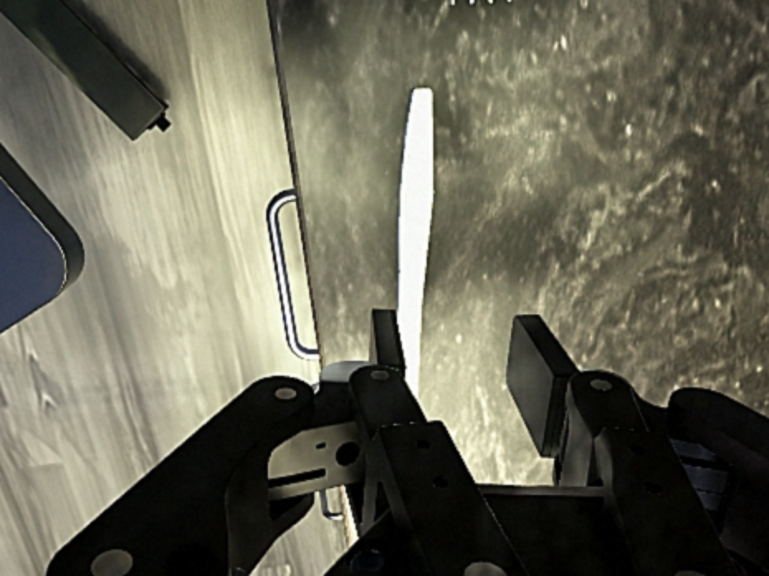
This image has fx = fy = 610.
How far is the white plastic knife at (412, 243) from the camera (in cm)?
22.9
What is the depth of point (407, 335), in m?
0.236
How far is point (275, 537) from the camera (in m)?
0.116
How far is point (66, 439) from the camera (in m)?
1.188
